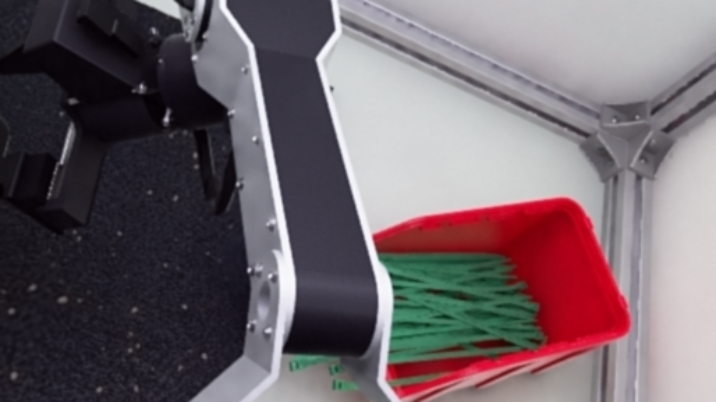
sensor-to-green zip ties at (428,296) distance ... 29.3 inches
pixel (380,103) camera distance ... 36.0 inches
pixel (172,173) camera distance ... 29.7 inches
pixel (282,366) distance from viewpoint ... 28.7 inches
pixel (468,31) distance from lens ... 37.2 inches
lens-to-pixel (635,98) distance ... 38.6 inches
